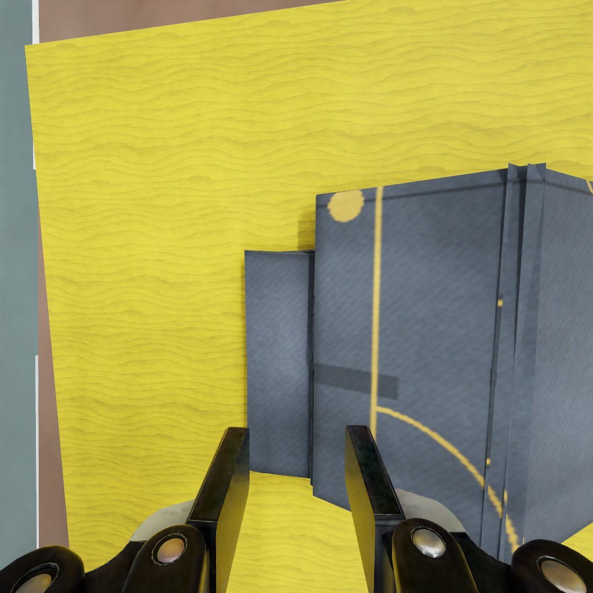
Question: How far back from the lens is the spot at pixel (x=231, y=148)? Tell me briefly.
Answer: Seen from the camera, the spot at pixel (x=231, y=148) lies at a depth of 164 millimetres.

Question: How far back from the lens is the spot at pixel (x=522, y=461)? Tell me briefly.
Answer: Seen from the camera, the spot at pixel (x=522, y=461) lies at a depth of 104 millimetres.

Question: How far back from the lens is the spot at pixel (x=592, y=326)? Tell me briefly.
Answer: Seen from the camera, the spot at pixel (x=592, y=326) lies at a depth of 119 millimetres.

